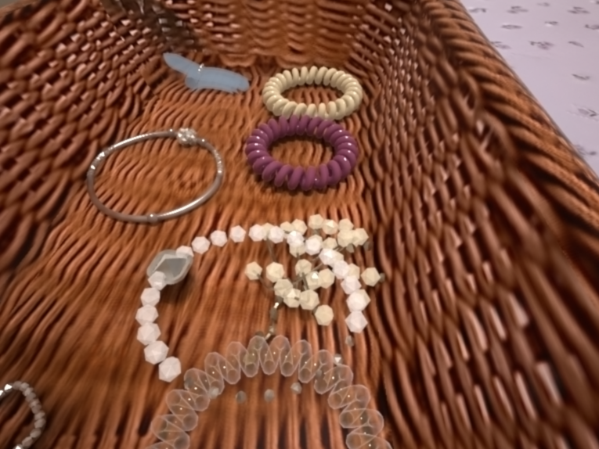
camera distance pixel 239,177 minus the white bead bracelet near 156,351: 0.064 m.
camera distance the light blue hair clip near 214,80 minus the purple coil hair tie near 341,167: 0.051 m.
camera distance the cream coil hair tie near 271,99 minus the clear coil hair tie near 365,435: 0.099 m.
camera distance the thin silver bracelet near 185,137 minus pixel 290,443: 0.076 m.
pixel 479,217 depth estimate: 0.078 m.
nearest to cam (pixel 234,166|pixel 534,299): Pixel 534,299.
